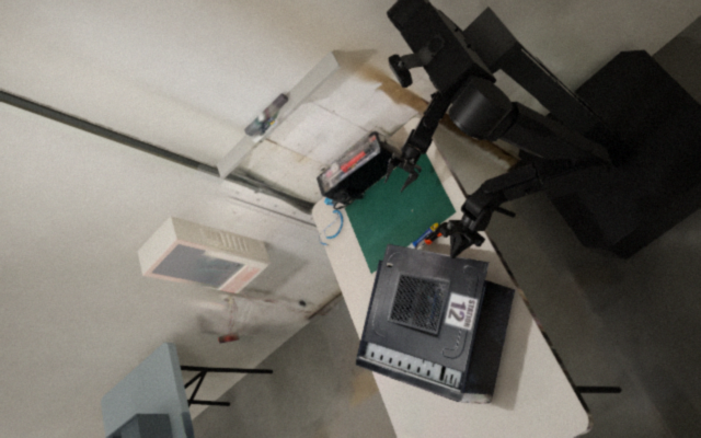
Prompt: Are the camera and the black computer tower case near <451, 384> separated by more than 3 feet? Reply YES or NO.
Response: YES

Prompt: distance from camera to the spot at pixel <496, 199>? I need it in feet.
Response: 5.9 feet

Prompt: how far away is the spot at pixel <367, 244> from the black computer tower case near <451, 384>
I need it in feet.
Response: 2.3 feet

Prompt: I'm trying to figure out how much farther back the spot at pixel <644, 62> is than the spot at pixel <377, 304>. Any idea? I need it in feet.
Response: 1.0 feet

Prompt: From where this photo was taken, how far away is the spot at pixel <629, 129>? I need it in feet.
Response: 7.8 feet

